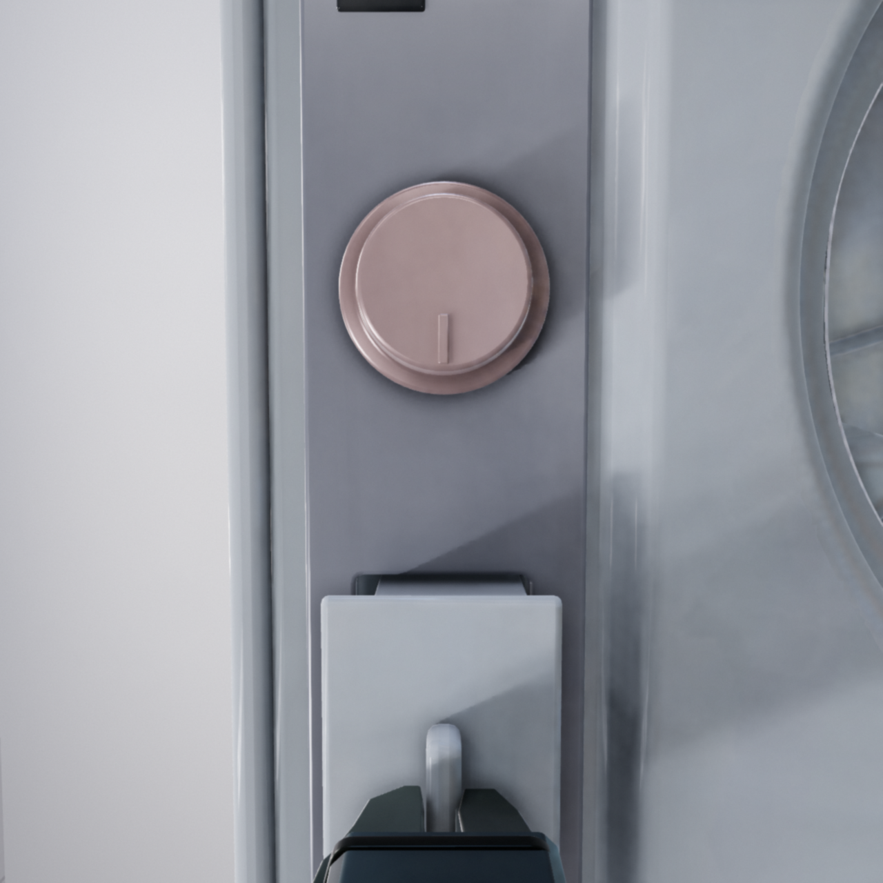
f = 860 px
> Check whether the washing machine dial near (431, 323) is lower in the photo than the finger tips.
no
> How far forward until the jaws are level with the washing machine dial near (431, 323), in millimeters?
25 millimeters
